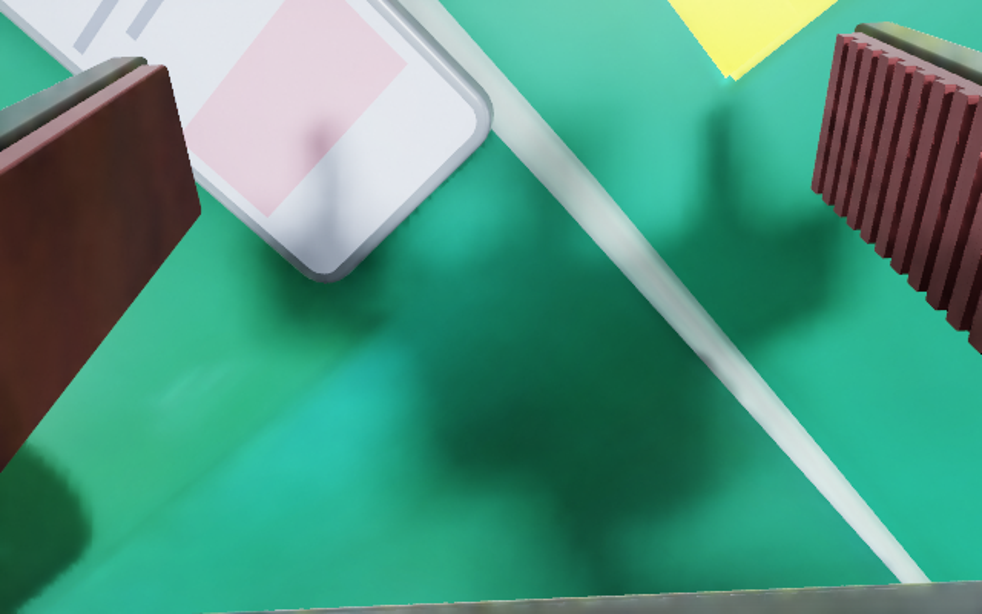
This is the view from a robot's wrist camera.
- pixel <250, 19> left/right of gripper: left
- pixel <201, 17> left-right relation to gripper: left
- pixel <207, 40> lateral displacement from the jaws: left 6.9cm
